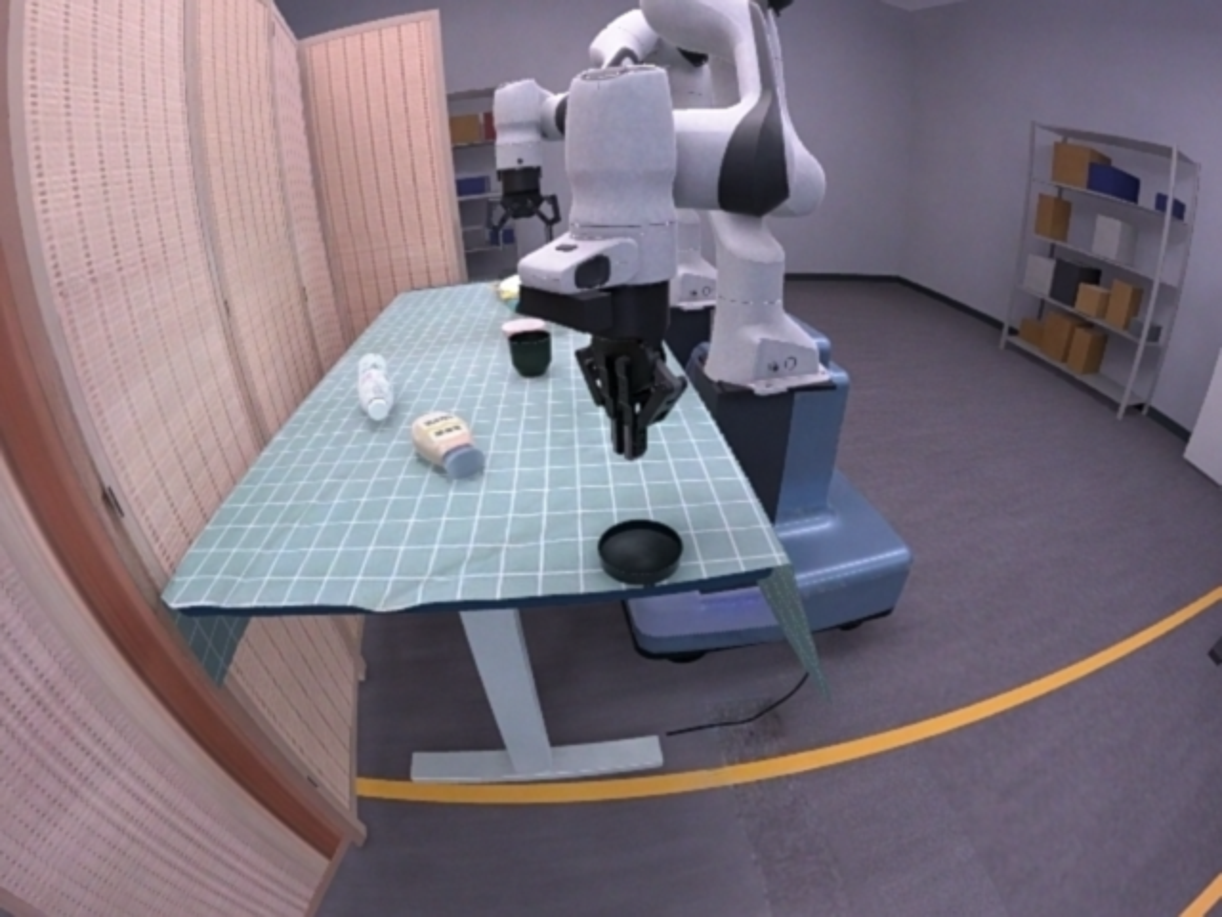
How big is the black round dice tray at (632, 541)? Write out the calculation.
Actual size ≈ 8.3 cm
Edges: (598, 553), (681, 553)
Apparent size = 681 - 598 = 83 px
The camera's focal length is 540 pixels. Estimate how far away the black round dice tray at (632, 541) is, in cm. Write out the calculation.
Distance from the camera = focal length * actual size / apparent size = 540 * 8.3 / 83 = 54.0 cm
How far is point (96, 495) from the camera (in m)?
0.40
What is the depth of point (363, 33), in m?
1.21
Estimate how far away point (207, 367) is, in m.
0.71
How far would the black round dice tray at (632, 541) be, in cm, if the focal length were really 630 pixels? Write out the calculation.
Distance from the camera = focal length * actual size / apparent size = 630 * 8.3 / 83 = 63.0 cm
